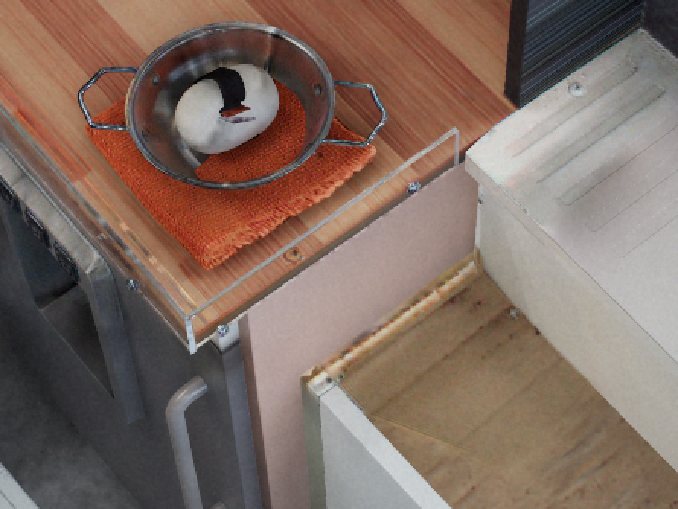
Out of the silver metal wok @ (143, 95) and the spot at (87, 355), which one is the farther away?

the spot at (87, 355)

What's the camera depth reading for the spot at (552, 444)?

103.4 cm

closer one? the spot at (145, 502) / the spot at (599, 226)

the spot at (599, 226)

So how far away from us is the spot at (421, 454) in this picture?

103.3 cm

Estimate the distance that separates the silver metal wok @ (143, 95) and the spot at (552, 444).

27.9 cm

